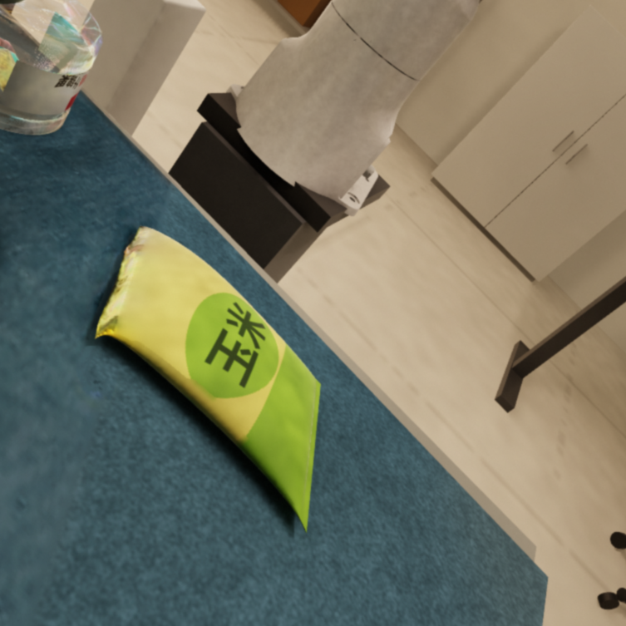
Distance between the yellow green snack bag at pixel (200,337) and the surface at (298,268) please
Give it in centimetres. 172.3 cm.
How far does the camera sit from the yellow green snack bag at pixel (200,337) (centimetres)? 35.2 cm.
The surface at (298,268) further away than the surface at (138,465)? Answer yes or no. Yes.
Work out how far the surface at (382,81) is from the camera's viewpoint. Give it in centimetres. 55.9 cm.
How far are the surface at (382,81) and the surface at (138,465) from each other (centimetres)? 40.5 cm.
What's the z-distance of the surface at (402,589) from the camera (centimetres)? 36.6 cm.
